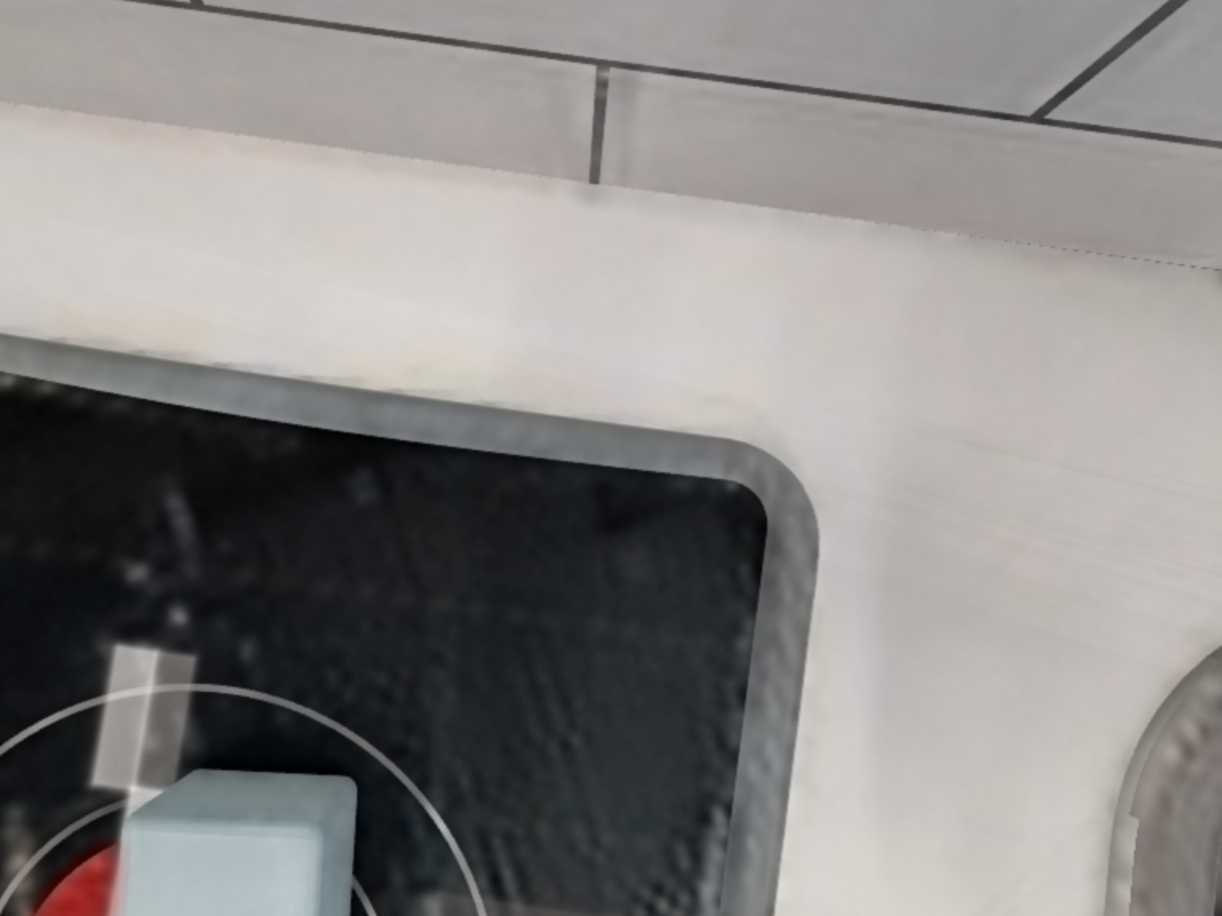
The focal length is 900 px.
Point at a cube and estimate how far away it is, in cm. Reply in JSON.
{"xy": [265, 887], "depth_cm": 10.5}
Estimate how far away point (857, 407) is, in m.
0.138
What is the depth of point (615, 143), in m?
0.126
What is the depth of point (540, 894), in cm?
12.9
